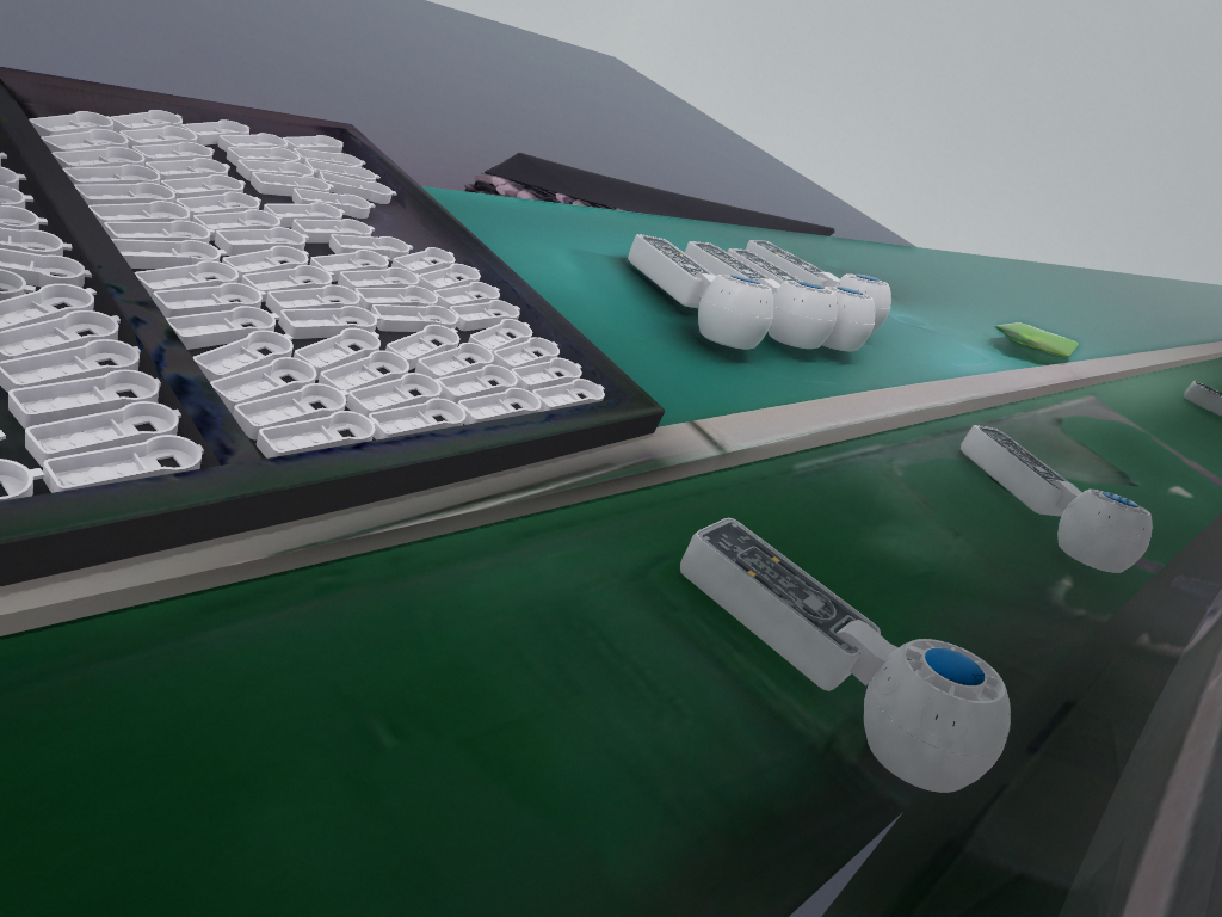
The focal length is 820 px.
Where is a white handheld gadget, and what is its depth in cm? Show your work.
Location: (927, 697)
Opposite edges: (681, 572), (1002, 753)
Span in the image = √((1002 − 681)² + (753 − 572)²) = 369 px
Actual span ≈ 16.8 cm
Depth = focal length × actual span ÷ span in the image = 820 × 16.8 ÷ 369 = 37.3 cm
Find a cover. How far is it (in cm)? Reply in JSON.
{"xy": [248, 222], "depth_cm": 52.5}
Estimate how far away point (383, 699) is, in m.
0.31
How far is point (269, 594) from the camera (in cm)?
32.8
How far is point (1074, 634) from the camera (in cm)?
56.2
